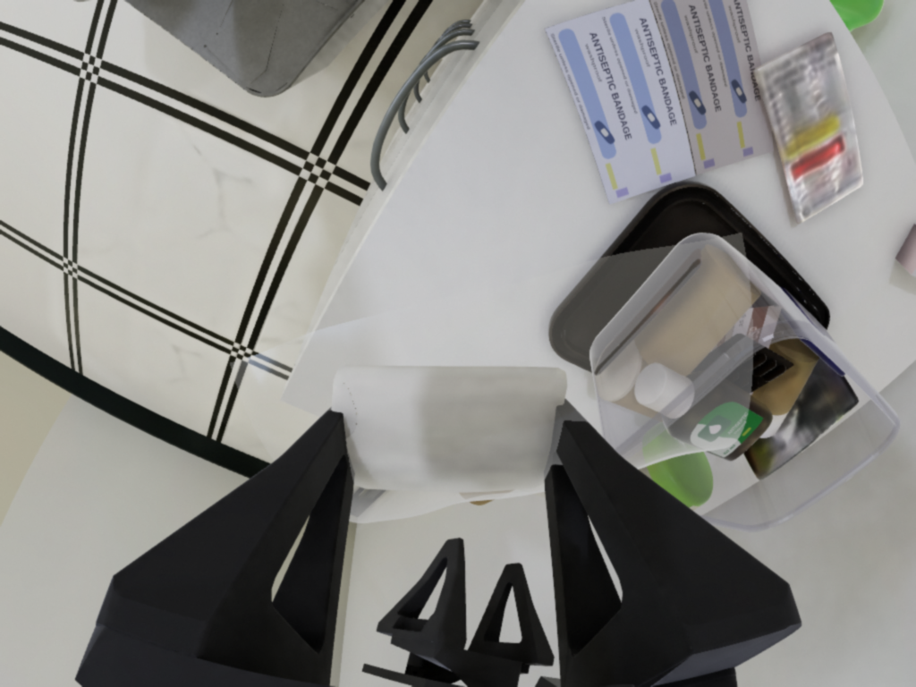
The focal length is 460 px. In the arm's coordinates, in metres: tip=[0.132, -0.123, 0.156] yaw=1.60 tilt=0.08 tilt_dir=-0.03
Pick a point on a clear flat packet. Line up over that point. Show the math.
Clear flat packet: pixel (816, 169)
Spot straight below the gripper: (457, 203)
Offset right in the picture ~ 0.187 m
Offset up in the picture ~ 0.045 m
Picture right, in the arm's axes = (cos(yaw), sin(yaw)) = (cos(1.60), sin(1.60)) = (-0.029, 1.000)
Picture up, in the arm's axes = (-sin(yaw), cos(yaw)) = (-1.000, -0.029)
Move = offset right * picture right + offset up * picture up = 0.187 * (-0.029, 1.000) + 0.045 * (-1.000, -0.029) = (-0.050, 0.186) m
New position = tip + move = (0.132, -0.123) + (-0.050, 0.186) = (0.082, 0.063) m
Distance to move = sqrt((-0.050)**2 + 0.186**2) = 0.193 m
Already lined up (within 0.02 m)? 0.193 >= 0.02, so no
